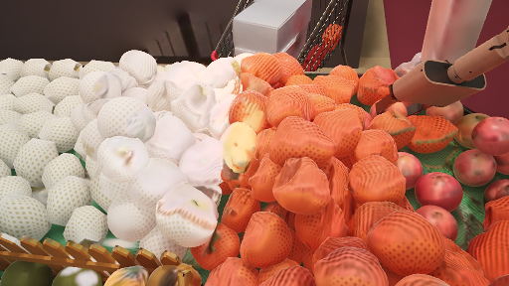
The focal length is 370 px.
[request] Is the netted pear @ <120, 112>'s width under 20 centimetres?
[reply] Yes.
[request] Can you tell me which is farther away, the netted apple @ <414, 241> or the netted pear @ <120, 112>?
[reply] Between the netted apple @ <414, 241> and the netted pear @ <120, 112>, the one lying at greater depth is the netted pear.
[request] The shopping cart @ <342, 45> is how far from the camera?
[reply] The distance from the camera to the shopping cart @ <342, 45> is 192.1 centimetres.
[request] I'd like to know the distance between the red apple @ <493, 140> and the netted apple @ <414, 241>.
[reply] The distance from the red apple @ <493, 140> to the netted apple @ <414, 241> is 39.5 centimetres.
